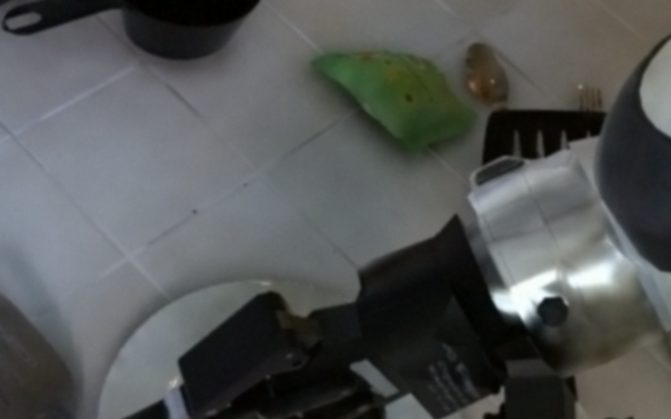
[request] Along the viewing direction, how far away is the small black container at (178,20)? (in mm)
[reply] Somewhere near 965mm.
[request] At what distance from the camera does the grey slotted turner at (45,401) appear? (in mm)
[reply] I'd estimate 756mm.
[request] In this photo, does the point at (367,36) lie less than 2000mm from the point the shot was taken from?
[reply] yes
